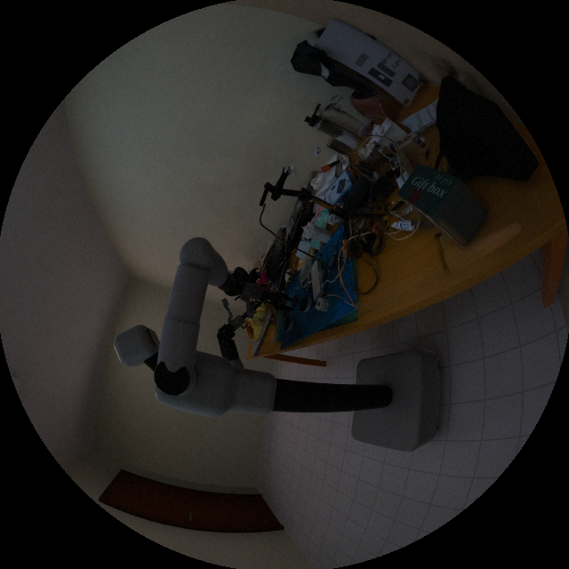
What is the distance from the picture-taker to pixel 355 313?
1.677 feet

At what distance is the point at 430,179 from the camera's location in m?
0.22

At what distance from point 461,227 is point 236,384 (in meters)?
0.67

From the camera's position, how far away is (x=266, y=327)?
4.049ft

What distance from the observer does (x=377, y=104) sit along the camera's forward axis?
439mm

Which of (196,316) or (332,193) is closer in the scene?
(196,316)

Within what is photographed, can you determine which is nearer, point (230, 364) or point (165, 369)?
point (165, 369)

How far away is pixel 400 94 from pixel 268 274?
4.150 ft

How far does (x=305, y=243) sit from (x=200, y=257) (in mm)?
655

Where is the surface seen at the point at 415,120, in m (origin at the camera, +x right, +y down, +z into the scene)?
(0.400, -0.500, 0.362)

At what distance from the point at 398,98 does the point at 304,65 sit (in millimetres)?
353

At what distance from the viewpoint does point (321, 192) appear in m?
0.86

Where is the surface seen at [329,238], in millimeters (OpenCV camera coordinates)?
(182, -185, 777)

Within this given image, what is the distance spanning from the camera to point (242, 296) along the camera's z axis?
2.606 ft

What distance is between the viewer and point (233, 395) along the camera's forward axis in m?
0.53

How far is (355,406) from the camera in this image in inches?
27.62

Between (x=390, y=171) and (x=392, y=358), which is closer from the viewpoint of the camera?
(x=390, y=171)
